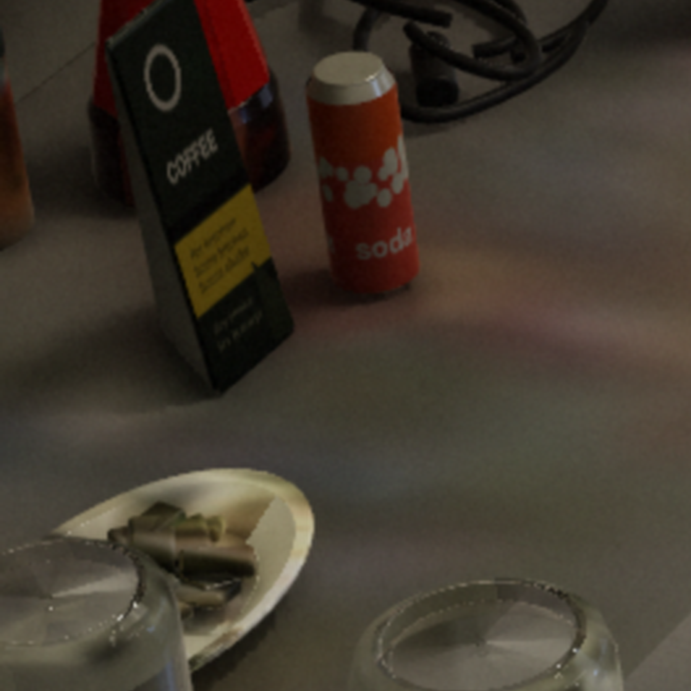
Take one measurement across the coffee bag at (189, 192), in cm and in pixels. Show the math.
True size ≈ 5.9 cm
Edge pixels: (136, 209), (245, 175)
Size in pixels = √((245 - 136)² + (209 - 175)²) = 114 px
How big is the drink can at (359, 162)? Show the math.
True size ≈ 12.6 cm
Edge pixels: (345, 52), (377, 292)
Size in pixels = √((377 - 345)² + (292 - 52)²) = 242 px
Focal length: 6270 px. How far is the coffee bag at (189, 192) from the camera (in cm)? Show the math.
Depth = focal length × true size / size in pixels = 6270 × 5.9 / 114 = 324.5 cm
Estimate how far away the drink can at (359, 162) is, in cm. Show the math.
Depth = focal length × true size / size in pixels = 6270 × 12.6 / 242 = 326.5 cm
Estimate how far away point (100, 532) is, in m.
3.00
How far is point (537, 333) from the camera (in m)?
3.16
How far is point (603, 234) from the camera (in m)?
3.24
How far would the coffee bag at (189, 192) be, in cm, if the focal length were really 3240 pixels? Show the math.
Depth = focal length × true size / size in pixels = 3240 × 5.9 / 114 = 167.7 cm
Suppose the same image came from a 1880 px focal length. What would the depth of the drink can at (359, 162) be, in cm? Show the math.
Depth = focal length × true size / size in pixels = 1880 × 12.6 / 242 = 97.9 cm
